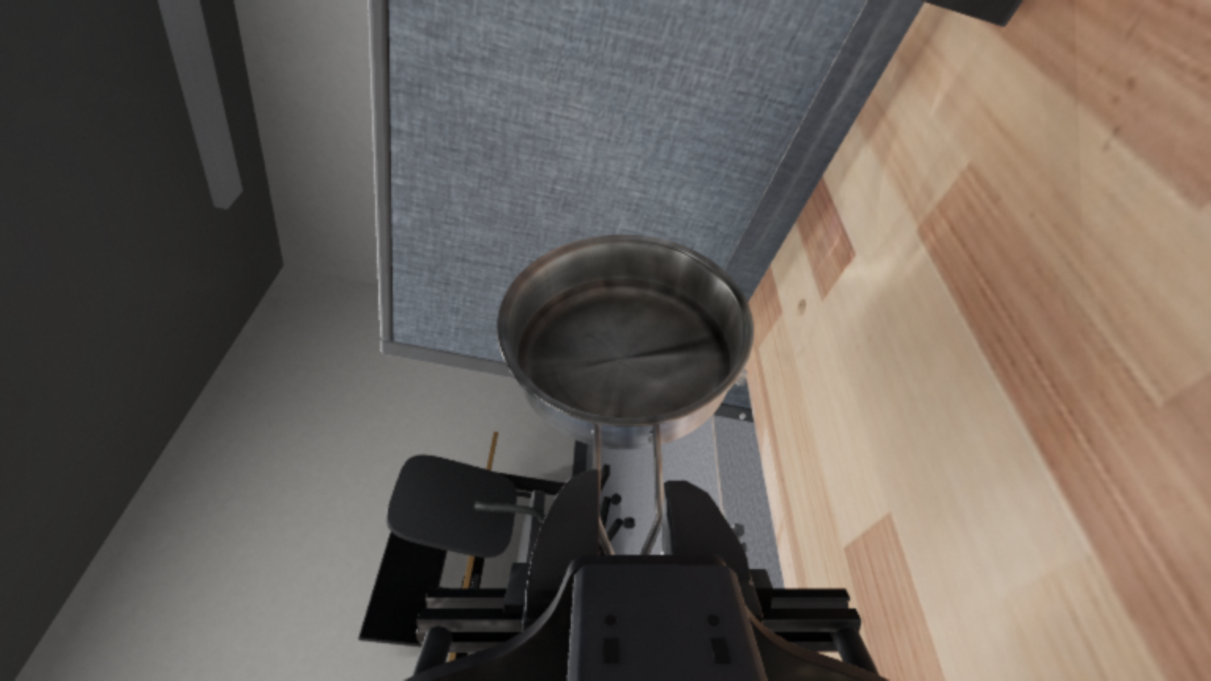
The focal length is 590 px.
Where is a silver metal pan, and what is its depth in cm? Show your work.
Pixel: (681, 330)
Edges: (558, 431), (745, 297)
Size in pixels = √((745 - 558)² + (431 - 297)²) = 230 px
True size ≈ 9.0 cm
Distance from the camera = focal length · true size / size in pixels = 590 · 9.0 / 230 = 23.1 cm
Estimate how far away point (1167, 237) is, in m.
0.131
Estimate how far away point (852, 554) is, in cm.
21.6
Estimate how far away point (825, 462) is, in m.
0.245
